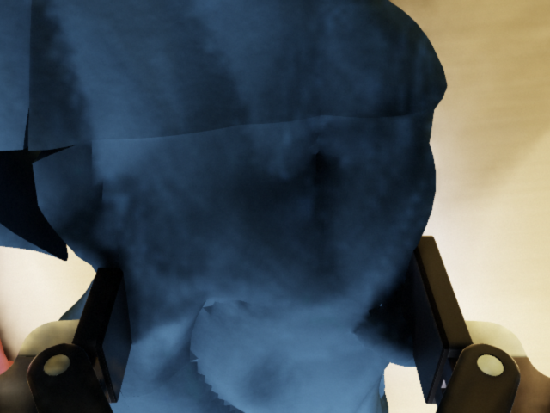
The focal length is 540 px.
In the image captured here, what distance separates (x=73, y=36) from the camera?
4.03 inches

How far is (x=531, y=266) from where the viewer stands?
0.23 m

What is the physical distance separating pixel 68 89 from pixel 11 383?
6.1 cm

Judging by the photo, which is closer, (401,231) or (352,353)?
(401,231)

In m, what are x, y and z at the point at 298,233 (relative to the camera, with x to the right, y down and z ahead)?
(0.005, 0.006, 0.122)

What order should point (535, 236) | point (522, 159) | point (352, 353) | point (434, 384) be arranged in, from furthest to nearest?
point (535, 236) > point (522, 159) > point (352, 353) > point (434, 384)

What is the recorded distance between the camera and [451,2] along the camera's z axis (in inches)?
6.38

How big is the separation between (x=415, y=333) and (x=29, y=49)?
0.358 feet

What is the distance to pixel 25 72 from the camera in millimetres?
98

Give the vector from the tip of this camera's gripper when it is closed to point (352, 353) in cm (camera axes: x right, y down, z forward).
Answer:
(2.5, 3.4, 0.5)

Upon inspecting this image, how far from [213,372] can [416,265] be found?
0.06 metres

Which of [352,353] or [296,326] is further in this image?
[352,353]

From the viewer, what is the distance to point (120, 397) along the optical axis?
152 mm

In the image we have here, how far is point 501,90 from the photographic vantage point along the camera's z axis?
0.18 metres

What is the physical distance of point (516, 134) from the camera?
189 mm

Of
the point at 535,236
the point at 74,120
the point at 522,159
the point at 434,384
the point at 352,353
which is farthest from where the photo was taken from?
the point at 535,236

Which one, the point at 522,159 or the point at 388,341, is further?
the point at 522,159

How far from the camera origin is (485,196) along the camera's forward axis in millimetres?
205

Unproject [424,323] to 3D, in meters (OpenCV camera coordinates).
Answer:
(0.036, 0.028, 0.130)

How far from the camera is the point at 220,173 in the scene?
0.11 metres

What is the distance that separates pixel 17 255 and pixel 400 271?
168 millimetres

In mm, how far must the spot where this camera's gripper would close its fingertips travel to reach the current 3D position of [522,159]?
101

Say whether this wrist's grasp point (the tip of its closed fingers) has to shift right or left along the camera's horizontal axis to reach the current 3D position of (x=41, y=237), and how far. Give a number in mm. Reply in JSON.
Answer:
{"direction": "left", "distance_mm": 53}

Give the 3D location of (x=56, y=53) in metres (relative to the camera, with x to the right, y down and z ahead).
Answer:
(-0.042, -0.029, 0.102)

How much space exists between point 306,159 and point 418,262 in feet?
0.13

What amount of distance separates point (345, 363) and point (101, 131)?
10.5 centimetres

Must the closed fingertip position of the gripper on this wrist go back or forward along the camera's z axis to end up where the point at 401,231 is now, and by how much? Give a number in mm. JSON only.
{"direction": "back", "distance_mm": 31}
